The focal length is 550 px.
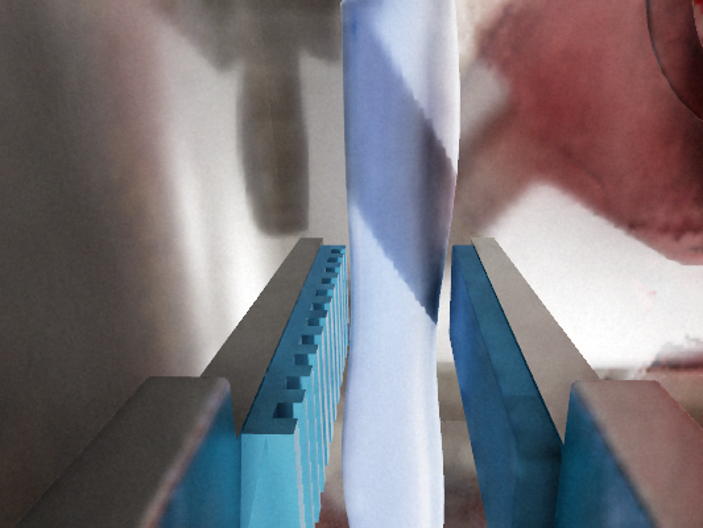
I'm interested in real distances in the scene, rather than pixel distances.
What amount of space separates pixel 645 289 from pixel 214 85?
0.429ft

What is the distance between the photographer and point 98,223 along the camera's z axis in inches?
4.93

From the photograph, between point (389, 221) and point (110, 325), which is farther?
point (110, 325)

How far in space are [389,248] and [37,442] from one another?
81 mm

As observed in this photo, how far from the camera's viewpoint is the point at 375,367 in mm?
86

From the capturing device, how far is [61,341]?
0.377 feet

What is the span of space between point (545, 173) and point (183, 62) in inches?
3.78

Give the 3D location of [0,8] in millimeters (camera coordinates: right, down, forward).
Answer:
(-61, -44, 98)

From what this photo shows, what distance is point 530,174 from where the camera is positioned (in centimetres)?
14.6

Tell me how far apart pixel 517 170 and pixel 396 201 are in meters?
0.08

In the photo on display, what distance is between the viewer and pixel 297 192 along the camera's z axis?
0.15 meters

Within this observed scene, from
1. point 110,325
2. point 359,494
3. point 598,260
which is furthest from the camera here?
point 598,260

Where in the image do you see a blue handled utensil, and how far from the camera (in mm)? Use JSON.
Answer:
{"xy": [381, 456], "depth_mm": 90}

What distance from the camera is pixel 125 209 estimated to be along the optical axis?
0.433 feet

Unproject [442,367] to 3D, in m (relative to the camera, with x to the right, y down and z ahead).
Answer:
(0.028, 0.032, 0.168)

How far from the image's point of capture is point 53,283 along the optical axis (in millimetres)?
113

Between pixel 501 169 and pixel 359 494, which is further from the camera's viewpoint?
pixel 501 169

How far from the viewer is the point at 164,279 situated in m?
0.14
